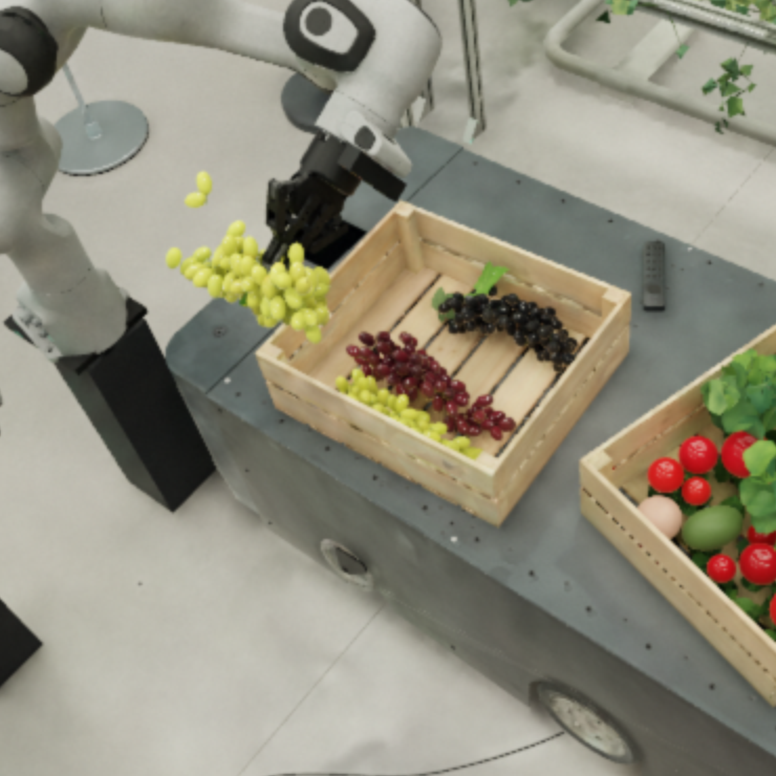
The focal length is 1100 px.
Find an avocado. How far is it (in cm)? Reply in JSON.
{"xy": [726, 523], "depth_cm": 146.5}
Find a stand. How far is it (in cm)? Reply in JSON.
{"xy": [108, 124], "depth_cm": 300.9}
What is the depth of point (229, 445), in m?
1.942
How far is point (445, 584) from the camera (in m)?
1.722
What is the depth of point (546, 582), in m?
1.553
